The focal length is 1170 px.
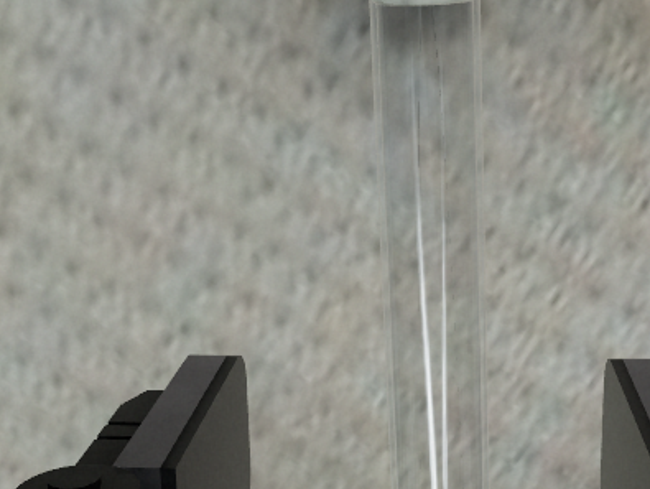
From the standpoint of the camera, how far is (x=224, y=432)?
0.142 meters

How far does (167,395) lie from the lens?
13.8 cm

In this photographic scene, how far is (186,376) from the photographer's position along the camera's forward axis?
14.4cm

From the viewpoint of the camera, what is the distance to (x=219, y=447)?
0.139 metres

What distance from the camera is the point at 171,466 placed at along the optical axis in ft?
0.390

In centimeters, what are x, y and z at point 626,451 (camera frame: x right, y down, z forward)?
(3.4, 2.4, 13.3)

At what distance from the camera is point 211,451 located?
0.135 m

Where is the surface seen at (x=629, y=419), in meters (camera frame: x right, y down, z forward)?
(0.034, 0.020, 0.130)

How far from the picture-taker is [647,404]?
131 mm

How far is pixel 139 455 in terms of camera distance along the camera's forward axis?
0.122 m

